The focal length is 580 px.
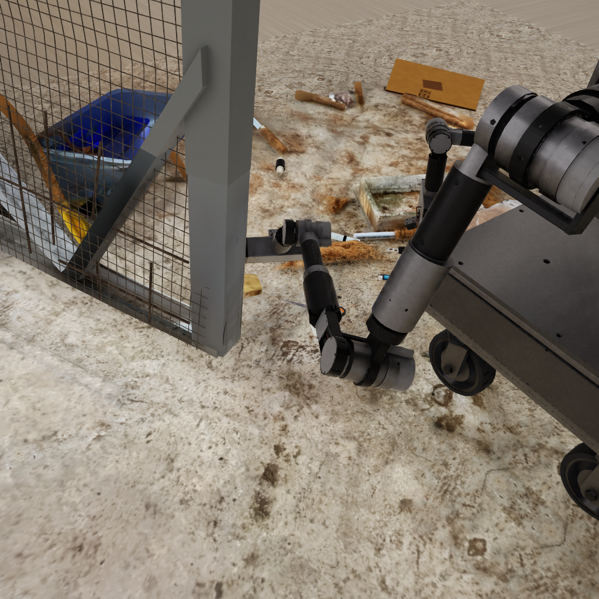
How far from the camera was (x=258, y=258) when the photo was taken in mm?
1261

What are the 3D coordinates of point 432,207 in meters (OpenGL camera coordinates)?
(0.168, 0.116, -0.728)

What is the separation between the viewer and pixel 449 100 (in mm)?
2396

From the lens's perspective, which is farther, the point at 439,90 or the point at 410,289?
the point at 439,90

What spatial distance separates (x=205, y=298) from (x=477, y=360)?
0.560 meters

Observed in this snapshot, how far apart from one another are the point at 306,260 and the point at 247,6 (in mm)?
430

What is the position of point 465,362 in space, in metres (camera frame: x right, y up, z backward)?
(0.347, -0.132, -1.207)

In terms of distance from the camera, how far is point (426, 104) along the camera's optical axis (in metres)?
2.276

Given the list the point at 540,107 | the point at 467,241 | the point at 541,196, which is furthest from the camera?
the point at 541,196

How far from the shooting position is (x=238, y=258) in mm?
1037

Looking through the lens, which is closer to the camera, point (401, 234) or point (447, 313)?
point (447, 313)

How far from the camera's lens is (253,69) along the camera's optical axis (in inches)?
32.39

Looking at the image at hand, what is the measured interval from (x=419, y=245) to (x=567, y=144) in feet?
0.703

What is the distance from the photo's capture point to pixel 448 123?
2.219m

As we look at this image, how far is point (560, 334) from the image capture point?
3.015 feet

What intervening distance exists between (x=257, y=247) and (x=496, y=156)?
671 millimetres

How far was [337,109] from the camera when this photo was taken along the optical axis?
226.0cm
